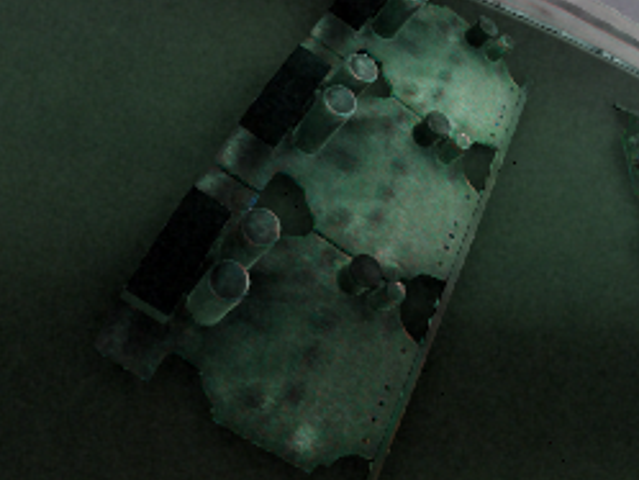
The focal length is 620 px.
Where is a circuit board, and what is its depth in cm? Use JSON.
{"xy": [298, 373], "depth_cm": 16.2}
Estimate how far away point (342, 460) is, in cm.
16.7
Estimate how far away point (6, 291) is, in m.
0.131
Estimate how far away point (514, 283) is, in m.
0.213
